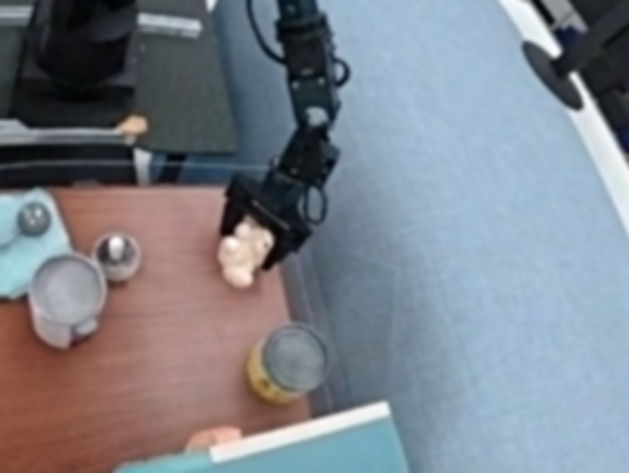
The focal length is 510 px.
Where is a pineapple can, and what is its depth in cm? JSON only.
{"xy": [298, 351], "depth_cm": 46.7}
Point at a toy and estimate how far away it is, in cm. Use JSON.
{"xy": [234, 263], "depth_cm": 49.7}
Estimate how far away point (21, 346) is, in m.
0.373
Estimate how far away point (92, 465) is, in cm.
37.3
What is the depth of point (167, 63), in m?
0.624
